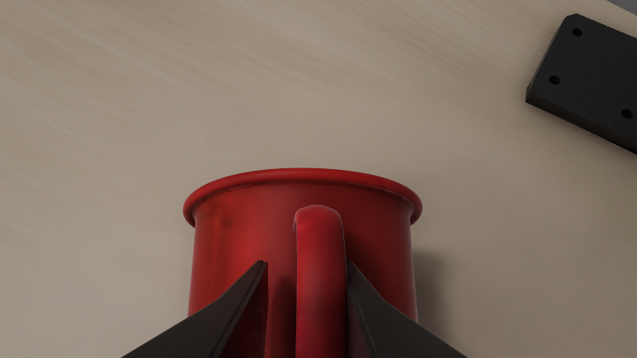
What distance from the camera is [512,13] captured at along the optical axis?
286 mm

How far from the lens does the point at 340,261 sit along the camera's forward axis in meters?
0.10

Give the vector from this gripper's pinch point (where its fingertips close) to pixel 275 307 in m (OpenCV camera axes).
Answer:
(-0.008, 0.008, 0.006)

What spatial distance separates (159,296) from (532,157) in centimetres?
19.6

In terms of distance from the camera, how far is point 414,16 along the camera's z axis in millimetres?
281

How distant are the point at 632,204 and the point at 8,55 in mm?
339

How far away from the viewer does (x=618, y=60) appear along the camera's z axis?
26.0cm

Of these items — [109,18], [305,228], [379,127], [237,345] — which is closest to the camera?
[237,345]

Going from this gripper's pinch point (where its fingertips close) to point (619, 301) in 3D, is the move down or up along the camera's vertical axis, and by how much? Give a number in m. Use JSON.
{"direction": "down", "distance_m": 0.029}

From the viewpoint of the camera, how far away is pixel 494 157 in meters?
0.24

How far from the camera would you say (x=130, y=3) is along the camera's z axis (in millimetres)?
276

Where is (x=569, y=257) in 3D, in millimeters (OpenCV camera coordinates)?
(119, 37, 221)

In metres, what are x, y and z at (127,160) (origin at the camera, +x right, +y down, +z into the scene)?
(-0.096, -0.009, 0.233)

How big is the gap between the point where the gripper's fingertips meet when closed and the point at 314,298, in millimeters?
23

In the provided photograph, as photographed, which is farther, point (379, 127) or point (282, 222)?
point (379, 127)

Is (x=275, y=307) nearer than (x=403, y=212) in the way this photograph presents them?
Yes

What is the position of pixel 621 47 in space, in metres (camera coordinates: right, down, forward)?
(0.172, -0.075, 0.264)

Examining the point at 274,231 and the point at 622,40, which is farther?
the point at 622,40

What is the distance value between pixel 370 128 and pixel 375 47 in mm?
55

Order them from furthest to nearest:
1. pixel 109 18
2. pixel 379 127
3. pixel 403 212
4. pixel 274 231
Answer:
pixel 109 18 → pixel 379 127 → pixel 403 212 → pixel 274 231

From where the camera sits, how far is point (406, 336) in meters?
0.08

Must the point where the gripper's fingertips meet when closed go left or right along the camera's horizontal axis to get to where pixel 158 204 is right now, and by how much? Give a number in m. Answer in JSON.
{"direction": "left", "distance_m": 0.073}

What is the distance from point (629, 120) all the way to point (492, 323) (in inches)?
5.21

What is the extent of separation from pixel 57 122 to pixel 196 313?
198 mm

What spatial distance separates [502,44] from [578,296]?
0.484 feet

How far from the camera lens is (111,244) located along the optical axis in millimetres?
214

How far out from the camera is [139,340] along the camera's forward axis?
0.20 meters
